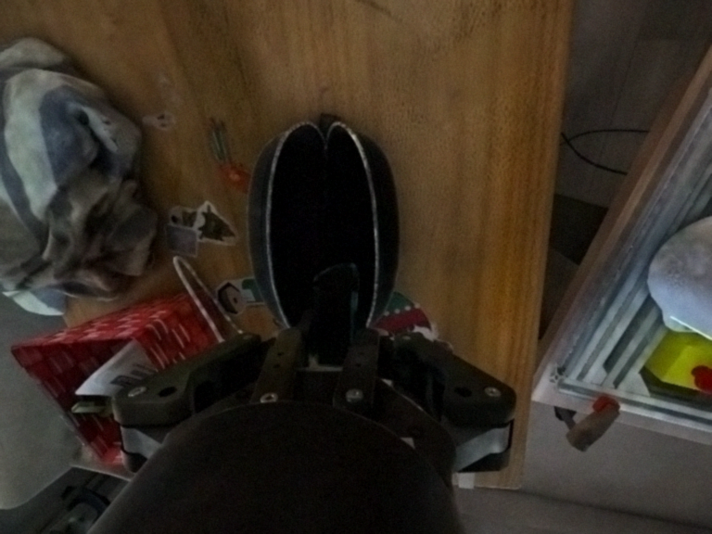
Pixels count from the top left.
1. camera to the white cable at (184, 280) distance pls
about 22.6 centimeters
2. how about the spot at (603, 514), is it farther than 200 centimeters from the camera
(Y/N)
N
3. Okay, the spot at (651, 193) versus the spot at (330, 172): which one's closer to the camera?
the spot at (330, 172)
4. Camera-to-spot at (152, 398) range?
about 9.4 centimeters
